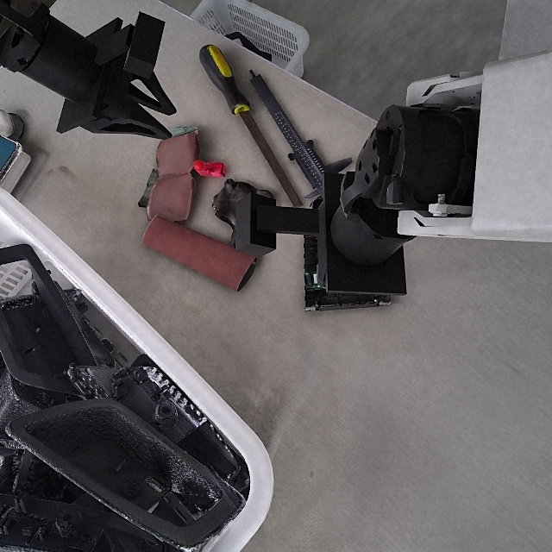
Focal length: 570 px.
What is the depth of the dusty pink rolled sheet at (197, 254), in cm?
68.1
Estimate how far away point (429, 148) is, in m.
0.318
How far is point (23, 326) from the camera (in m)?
0.618
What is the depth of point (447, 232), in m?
0.320
